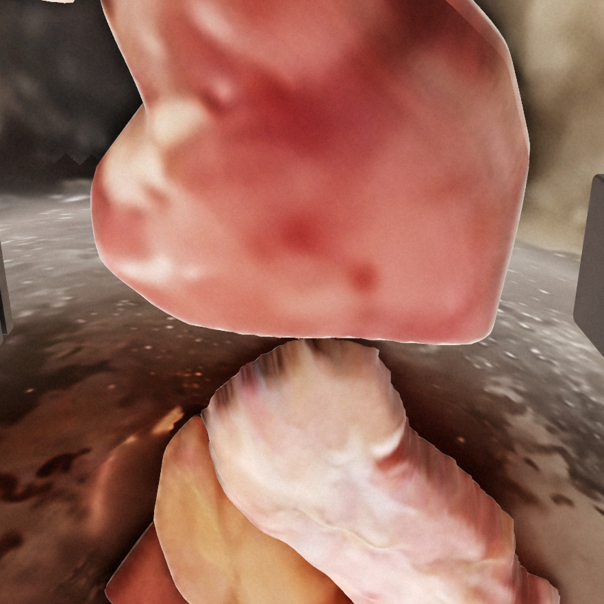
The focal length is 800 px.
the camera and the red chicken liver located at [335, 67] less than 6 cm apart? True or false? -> false
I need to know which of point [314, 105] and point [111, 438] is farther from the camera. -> Point [111, 438] is more distant.
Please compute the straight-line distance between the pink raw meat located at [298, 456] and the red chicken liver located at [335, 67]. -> They're about 21.7 cm apart.
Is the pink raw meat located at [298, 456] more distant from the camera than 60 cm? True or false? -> false
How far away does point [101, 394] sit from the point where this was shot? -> 33.7 cm or so.
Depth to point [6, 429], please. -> 32.8 cm from the camera.
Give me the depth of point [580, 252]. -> That's 14.3 cm.
